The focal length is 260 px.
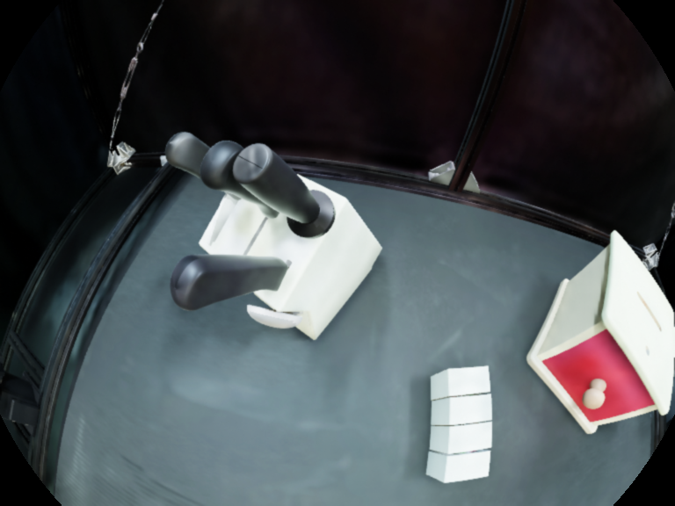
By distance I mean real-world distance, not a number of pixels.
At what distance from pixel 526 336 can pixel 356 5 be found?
38.8 centimetres

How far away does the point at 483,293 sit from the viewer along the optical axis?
0.25m

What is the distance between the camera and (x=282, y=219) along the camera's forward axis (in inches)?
5.03

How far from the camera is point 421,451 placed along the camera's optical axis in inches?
6.25

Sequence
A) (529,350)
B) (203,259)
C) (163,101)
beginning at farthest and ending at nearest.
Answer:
1. (163,101)
2. (529,350)
3. (203,259)

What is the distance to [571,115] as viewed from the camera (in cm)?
19.4

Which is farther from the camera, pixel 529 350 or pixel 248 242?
pixel 529 350

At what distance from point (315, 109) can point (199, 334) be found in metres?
0.28

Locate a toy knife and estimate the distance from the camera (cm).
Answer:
(194, 284), 6.9 cm

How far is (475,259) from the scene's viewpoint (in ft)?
0.90

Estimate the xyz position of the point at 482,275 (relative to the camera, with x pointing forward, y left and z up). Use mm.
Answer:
(261, -166, -26)

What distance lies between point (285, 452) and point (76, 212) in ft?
1.56

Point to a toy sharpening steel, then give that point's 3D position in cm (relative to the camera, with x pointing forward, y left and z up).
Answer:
[253, 162], at (7.1, 2.5, 2.7)

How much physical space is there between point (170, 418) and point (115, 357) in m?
0.09

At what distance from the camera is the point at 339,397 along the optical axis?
186 millimetres

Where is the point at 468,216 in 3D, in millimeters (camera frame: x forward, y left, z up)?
(315, -178, 49)

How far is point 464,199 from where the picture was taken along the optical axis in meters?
0.33

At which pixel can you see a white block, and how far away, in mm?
[463,415], 145 mm

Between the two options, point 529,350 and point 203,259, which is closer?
point 203,259

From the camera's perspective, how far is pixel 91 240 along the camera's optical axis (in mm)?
263
